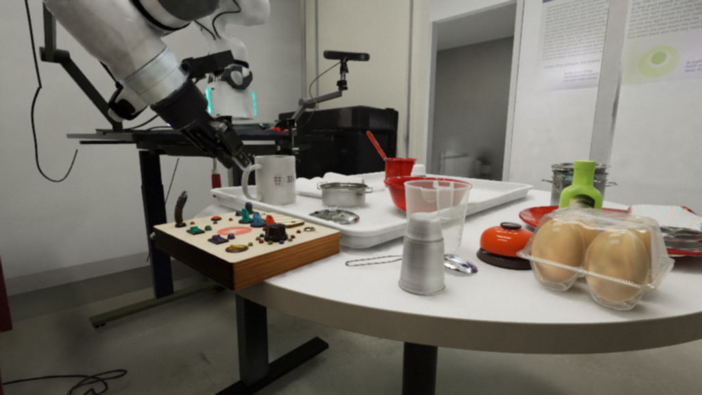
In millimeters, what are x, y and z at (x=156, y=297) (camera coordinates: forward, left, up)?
(1709, 973, -499)

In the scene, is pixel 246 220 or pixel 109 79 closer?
pixel 246 220

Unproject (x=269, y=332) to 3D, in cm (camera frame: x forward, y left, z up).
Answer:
(155.5, 37.0, -61.3)

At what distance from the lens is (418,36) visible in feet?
6.917

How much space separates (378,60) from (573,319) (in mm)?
2327

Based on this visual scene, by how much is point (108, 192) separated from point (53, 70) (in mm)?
725

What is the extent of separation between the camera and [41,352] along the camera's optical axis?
139.2 cm

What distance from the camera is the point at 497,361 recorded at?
1.371 m

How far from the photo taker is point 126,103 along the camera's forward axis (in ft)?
1.656

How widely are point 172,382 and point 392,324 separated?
128.9 centimetres

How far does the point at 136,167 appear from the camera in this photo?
7.272 ft

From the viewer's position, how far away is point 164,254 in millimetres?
1706

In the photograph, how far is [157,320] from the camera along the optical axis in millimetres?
1643

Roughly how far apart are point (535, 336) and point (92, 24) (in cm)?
59.6

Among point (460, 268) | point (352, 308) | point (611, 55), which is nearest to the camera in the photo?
point (352, 308)

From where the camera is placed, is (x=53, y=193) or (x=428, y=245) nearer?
(x=428, y=245)

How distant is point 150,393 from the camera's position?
118.0 centimetres
